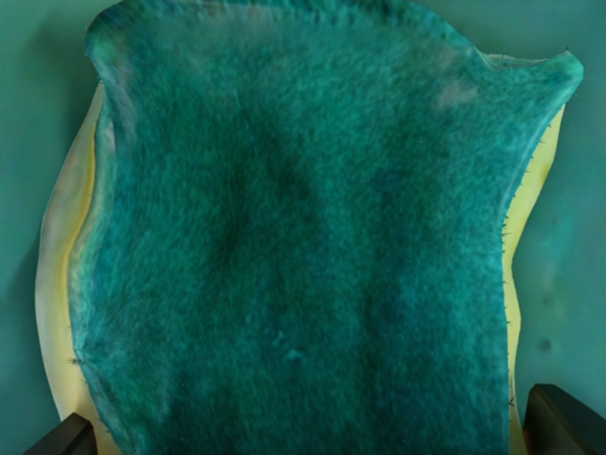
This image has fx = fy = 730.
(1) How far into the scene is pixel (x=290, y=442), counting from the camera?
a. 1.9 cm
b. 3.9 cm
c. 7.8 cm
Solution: c. 7.8 cm
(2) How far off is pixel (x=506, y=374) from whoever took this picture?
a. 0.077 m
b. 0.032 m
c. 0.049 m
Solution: a. 0.077 m
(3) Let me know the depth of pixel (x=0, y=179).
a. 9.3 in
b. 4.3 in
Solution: b. 4.3 in
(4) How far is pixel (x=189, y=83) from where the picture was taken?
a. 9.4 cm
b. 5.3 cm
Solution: a. 9.4 cm
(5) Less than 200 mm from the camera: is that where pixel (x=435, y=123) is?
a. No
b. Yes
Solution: b. Yes
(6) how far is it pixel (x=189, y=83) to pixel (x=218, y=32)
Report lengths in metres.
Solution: 0.008 m
